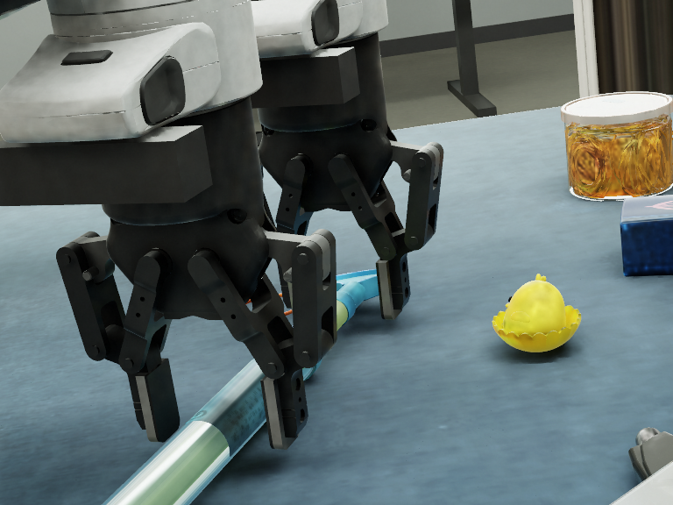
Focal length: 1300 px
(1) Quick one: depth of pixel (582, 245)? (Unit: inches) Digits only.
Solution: 35.3
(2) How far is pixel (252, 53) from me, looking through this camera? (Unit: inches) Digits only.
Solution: 22.5
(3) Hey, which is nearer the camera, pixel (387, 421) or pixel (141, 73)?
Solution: pixel (141, 73)
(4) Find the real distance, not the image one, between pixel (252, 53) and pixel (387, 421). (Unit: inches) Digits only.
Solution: 8.2
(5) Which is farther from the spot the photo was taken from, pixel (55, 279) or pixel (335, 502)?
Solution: pixel (55, 279)
